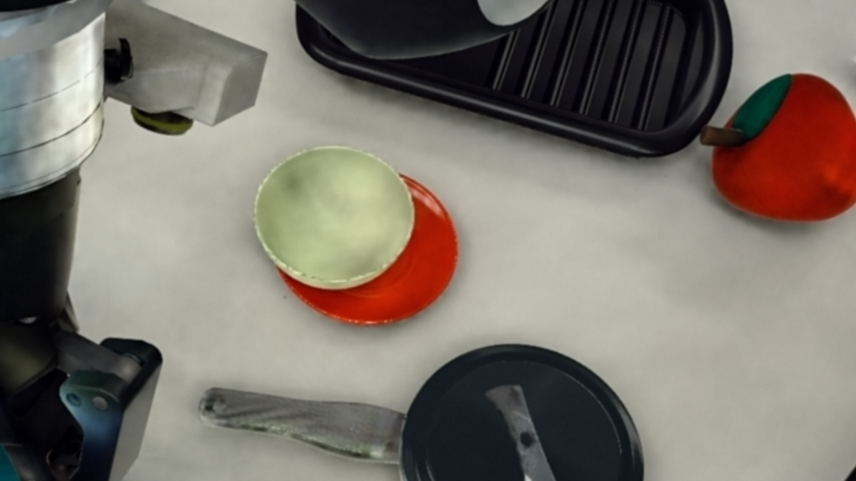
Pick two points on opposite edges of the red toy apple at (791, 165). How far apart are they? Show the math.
True span ≈ 7.6 cm
Endpoints: (755, 91), (819, 220)
Apparent span = sqrt((819 - 755)^2 + (220 - 91)^2) = 144 px
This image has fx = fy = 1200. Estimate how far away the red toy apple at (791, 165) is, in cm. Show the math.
Distance from the camera = focal length * true span / apparent span = 1200 * 7.6 / 144 = 63.3 cm
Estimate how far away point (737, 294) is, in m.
0.644
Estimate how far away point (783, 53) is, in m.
0.740
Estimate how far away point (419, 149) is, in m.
0.688
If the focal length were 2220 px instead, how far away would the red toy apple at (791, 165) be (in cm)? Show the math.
Distance from the camera = focal length * true span / apparent span = 2220 * 7.6 / 144 = 117.2 cm
